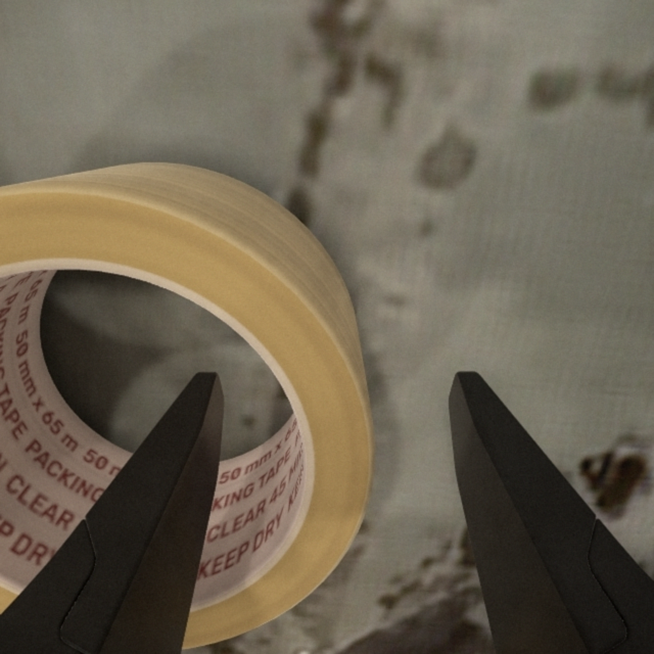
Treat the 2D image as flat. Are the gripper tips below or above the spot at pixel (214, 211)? below
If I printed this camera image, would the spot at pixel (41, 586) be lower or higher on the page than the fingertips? lower
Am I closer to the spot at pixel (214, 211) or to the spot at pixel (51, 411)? spot at pixel (214, 211)
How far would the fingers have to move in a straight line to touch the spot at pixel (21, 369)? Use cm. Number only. 8
